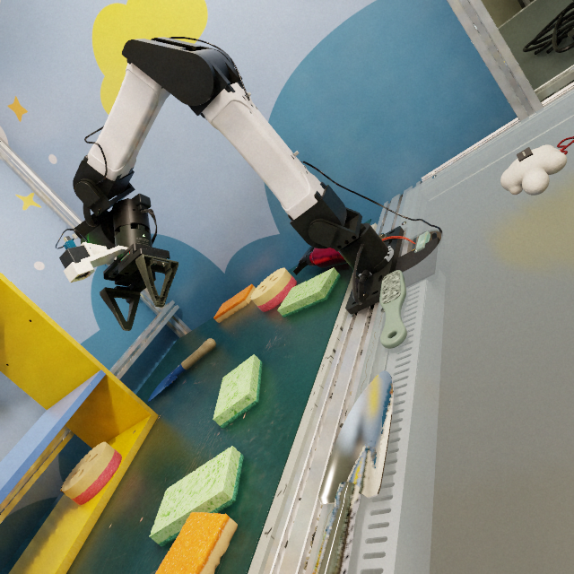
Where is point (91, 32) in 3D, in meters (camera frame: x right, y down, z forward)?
(-0.418, -0.543, 0.961)

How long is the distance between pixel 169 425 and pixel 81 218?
2.393 feet

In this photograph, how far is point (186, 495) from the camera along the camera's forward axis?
525 mm

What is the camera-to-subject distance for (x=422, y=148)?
35.20 inches

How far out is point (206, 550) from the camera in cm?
42.0

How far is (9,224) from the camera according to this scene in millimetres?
1135

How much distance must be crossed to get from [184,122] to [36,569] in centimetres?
87.3

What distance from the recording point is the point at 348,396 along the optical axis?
19.89 inches

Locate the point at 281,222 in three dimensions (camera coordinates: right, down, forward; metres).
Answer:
(-0.014, -0.154, 1.084)

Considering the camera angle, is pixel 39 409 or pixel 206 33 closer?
pixel 206 33

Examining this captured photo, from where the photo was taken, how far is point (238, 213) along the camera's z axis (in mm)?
1103

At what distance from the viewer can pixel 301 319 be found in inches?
30.35

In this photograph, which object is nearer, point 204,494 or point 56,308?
point 204,494

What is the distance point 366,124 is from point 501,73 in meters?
0.250

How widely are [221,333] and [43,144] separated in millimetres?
679

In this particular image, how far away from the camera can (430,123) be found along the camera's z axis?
0.864m

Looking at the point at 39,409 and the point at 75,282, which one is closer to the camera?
the point at 39,409
